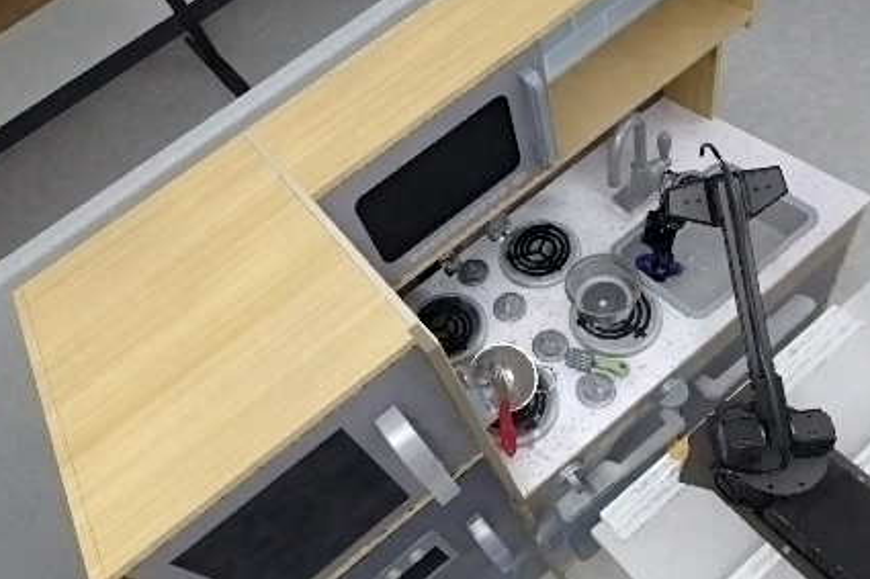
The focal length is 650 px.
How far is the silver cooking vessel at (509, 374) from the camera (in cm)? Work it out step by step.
Physical size ≈ 9.6 cm
Edge pixels: (483, 348), (532, 397)
Apparent size = √((532 − 483)² + (397 − 348)²) = 69 px
Distance = focal length × physical size / apparent size = 650 × 9.6 / 69 = 90.4 cm
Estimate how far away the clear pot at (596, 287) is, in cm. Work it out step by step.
Physical size ≈ 11.1 cm
Edge pixels: (577, 260), (630, 312)
Apparent size = √((630 − 577)² + (312 − 260)²) = 74 px
Distance = focal length × physical size / apparent size = 650 × 11.1 / 74 = 97.5 cm
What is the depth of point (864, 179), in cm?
164.8
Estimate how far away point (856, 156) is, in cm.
169.2
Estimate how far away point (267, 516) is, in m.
0.562
